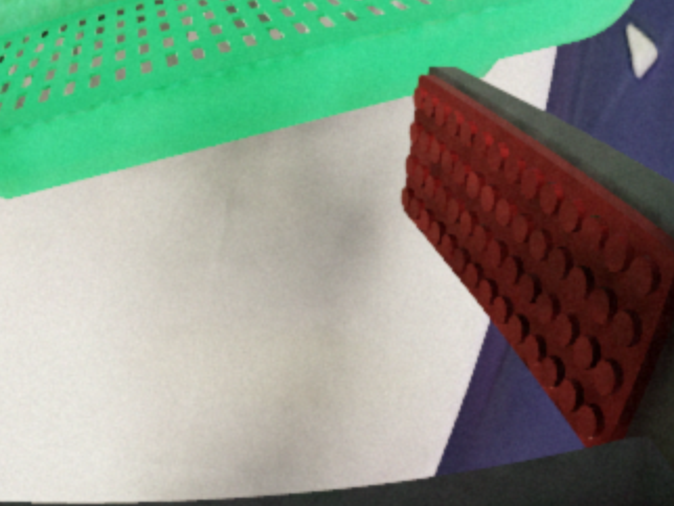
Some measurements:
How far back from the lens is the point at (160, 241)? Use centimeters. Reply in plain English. The camera sees the point at (160, 241) at a depth of 29.3 cm.
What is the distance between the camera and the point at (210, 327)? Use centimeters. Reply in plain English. The picture puts the point at (210, 327) at a depth of 31.6 cm.
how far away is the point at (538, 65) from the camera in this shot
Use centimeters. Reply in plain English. From the lens, the point at (538, 65) is about 30.3 cm away.
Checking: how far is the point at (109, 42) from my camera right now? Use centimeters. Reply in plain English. In this image, the depth of the point at (109, 42) is roughly 20.2 cm.
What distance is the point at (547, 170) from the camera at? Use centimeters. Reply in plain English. The camera sees the point at (547, 170) at a depth of 7.0 cm.
